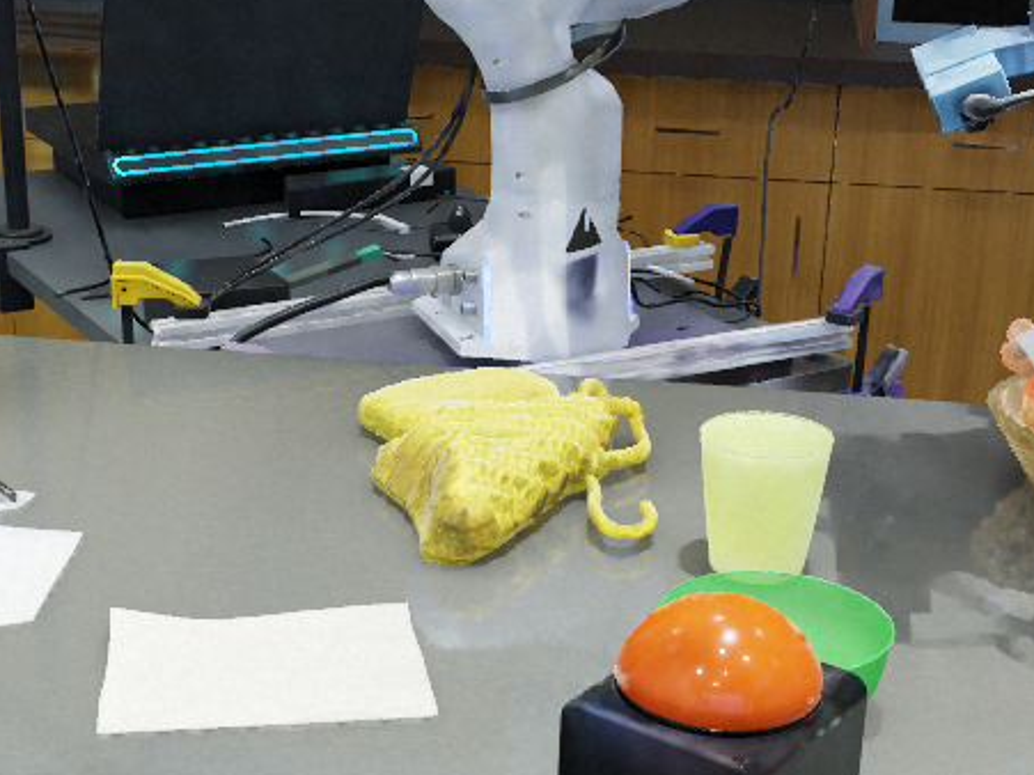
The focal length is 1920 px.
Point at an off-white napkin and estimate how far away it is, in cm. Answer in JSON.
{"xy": [202, 663], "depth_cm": 101.4}
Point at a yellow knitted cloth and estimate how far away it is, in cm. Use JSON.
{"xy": [510, 450], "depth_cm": 119.6}
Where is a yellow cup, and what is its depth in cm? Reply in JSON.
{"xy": [771, 517], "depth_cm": 109.8}
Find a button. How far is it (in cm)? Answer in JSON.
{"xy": [705, 732], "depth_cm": 79.6}
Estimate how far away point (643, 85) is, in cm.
295.7
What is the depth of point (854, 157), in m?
2.948
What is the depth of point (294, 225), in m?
2.195
